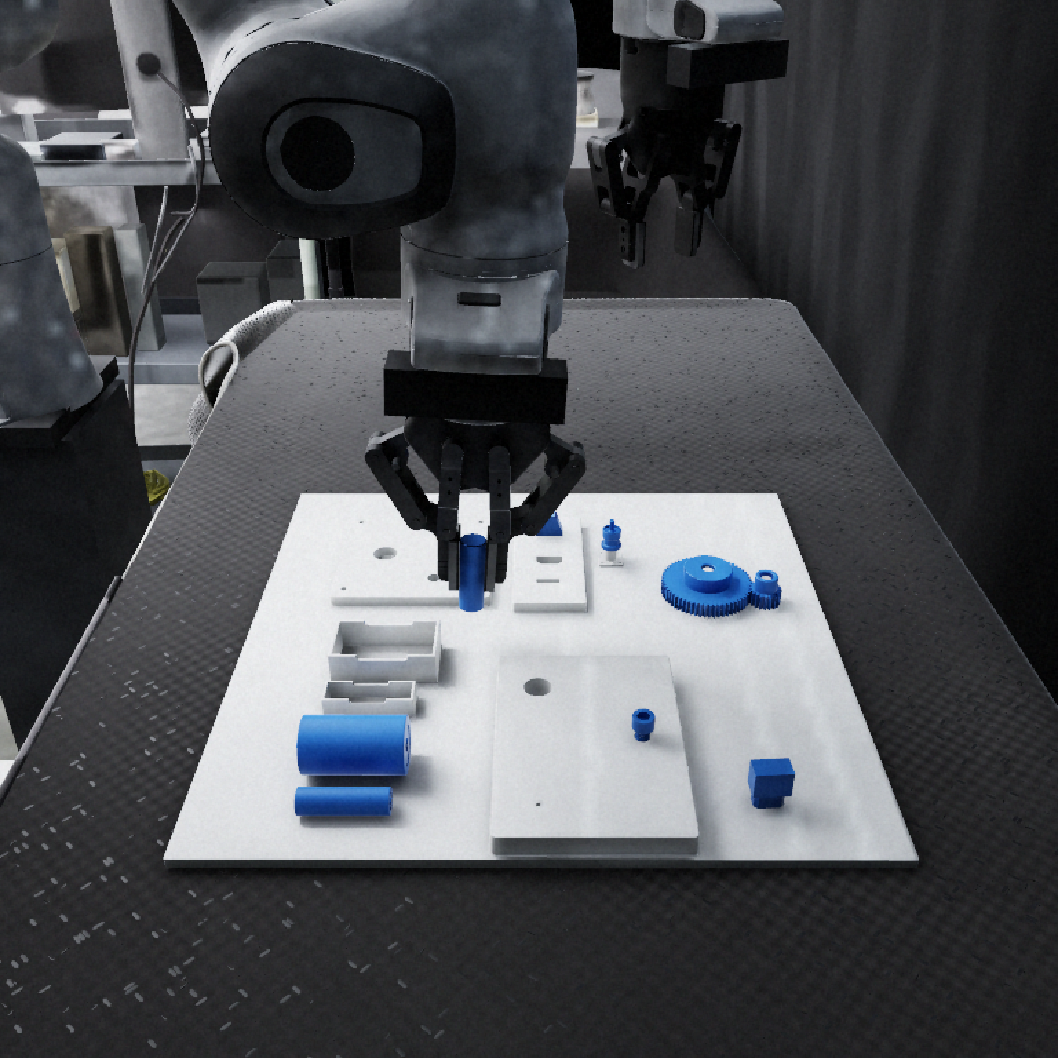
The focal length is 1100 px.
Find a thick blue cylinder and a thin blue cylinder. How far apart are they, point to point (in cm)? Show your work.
Thick blue cylinder: at (317, 751), depth ~ 59.1 cm
Thin blue cylinder: at (332, 796), depth ~ 57.7 cm
Offset across the image ~ 2.3 cm
Depth offset = 59.1 - 57.7 = 1.4 cm
Total distance = sqrt(offset across the image**2 + depth offset**2) = sqrt(2.3**2 + 1.4**2) = 2.7 cm
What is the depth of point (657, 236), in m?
2.005
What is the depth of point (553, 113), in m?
0.519
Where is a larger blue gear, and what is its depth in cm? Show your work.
Location: (712, 595)
Opposite edges: (661, 586), (748, 586)
Apparent size = 748 - 661 = 87 px
Real size ~ 5.9 cm
Distance = focal length * real size / apparent size = 1100 * 5.9 / 87 = 74.6 cm
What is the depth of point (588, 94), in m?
2.271
